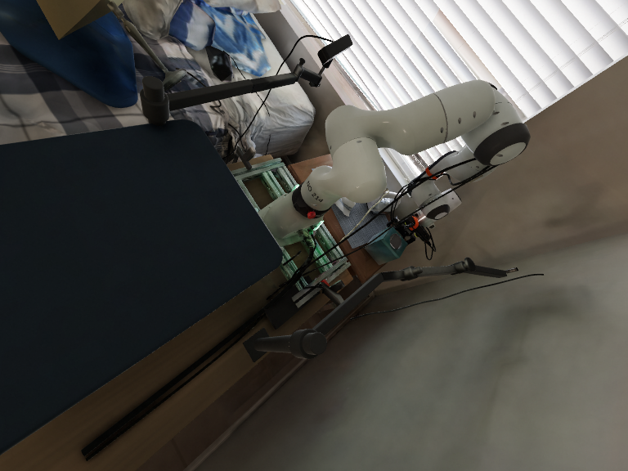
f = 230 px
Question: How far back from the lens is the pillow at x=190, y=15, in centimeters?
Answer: The range from the camera to the pillow at x=190, y=15 is 101.8cm.

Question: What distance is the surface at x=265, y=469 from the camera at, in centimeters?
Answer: The surface at x=265, y=469 appears at a camera distance of 72.6cm.

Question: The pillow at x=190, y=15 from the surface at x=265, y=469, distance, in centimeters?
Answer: As the crow flies, the pillow at x=190, y=15 to the surface at x=265, y=469 is 175.6cm.

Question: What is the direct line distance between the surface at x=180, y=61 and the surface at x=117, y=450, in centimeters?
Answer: The segment joining the surface at x=180, y=61 and the surface at x=117, y=450 has a length of 130.8cm.

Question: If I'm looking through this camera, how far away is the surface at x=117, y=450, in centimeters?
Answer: The distance from the camera to the surface at x=117, y=450 is 46.4cm.

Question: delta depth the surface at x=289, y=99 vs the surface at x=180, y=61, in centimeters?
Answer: Subtracting the depth of the surface at x=180, y=61 from that of the surface at x=289, y=99 gives 26.3cm.

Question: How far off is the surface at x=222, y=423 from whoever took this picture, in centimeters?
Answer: Along the camera's viewing axis, the surface at x=222, y=423 is 110.8cm out.

